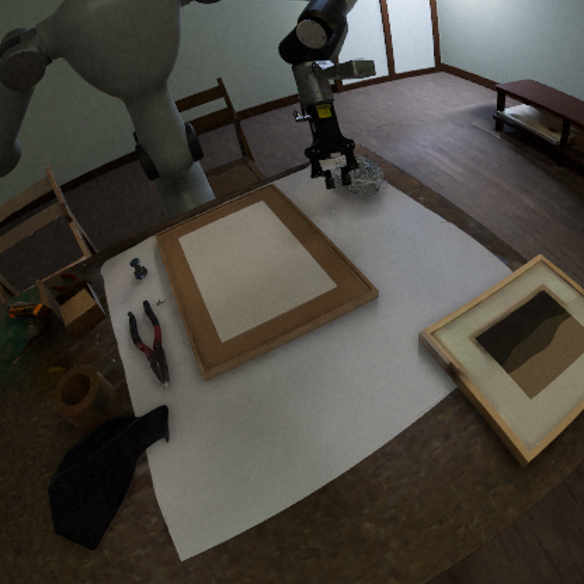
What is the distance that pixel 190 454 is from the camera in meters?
0.430

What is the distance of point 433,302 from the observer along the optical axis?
0.526 metres

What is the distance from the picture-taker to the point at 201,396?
487 mm

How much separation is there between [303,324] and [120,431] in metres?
0.292

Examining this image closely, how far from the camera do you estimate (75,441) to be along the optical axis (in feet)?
1.512

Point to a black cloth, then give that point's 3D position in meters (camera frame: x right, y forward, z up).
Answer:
[75, 496], at (-0.280, 0.394, -0.271)

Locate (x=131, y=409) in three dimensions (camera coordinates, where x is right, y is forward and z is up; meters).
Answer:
(-0.225, 0.489, -0.167)

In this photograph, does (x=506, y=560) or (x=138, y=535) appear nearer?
(x=138, y=535)

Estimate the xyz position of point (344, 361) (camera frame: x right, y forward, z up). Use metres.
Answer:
(0.069, 0.488, -0.090)

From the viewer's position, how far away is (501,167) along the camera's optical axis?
2.012 meters

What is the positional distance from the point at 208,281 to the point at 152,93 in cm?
46.4

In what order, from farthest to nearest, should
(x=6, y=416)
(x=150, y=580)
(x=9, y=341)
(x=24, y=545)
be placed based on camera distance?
(x=9, y=341), (x=6, y=416), (x=24, y=545), (x=150, y=580)

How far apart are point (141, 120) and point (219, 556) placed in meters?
0.847

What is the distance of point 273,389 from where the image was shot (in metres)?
0.478

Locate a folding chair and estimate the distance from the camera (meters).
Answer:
(2, 211), 1.194 meters

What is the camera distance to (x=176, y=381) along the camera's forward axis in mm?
511

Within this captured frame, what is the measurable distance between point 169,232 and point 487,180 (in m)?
1.898

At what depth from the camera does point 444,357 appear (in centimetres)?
44.1

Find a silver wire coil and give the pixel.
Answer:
(365, 183)
